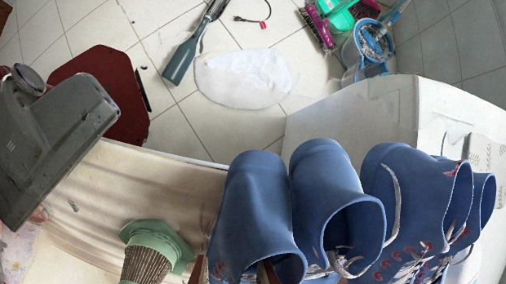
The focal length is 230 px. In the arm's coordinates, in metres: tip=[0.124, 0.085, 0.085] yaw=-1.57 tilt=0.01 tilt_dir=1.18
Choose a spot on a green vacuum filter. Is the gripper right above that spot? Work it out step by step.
Green vacuum filter: pixel (158, 241)
Going straight down, the gripper lands at: (232, 263)
Gap right in the picture ≈ -0.085 m
Gap up in the picture ≈ -0.036 m, after correcting for the viewing angle (in raw pixels, the point is above the landing spot)
Picture right, in the arm's axes = (cos(yaw), sin(yaw)) = (cos(-1.57), sin(-1.57)) = (0.001, -1.000)
Picture up, in the arm's axes = (-sin(yaw), cos(yaw)) = (1.000, 0.001)
Move = gap right · picture right + gap up · picture up = -0.085 · (0.001, -1.000) + (-0.036) · (1.000, 0.001) = (-0.036, 0.085) m
New position = tip + move = (0.124, 0.085) + (-0.036, 0.085) = (0.088, 0.170) m
Distance to move = √((-0.036)² + 0.085²) = 0.092 m
Lined up (within 0.02 m)? 0.092 ≥ 0.02, so no
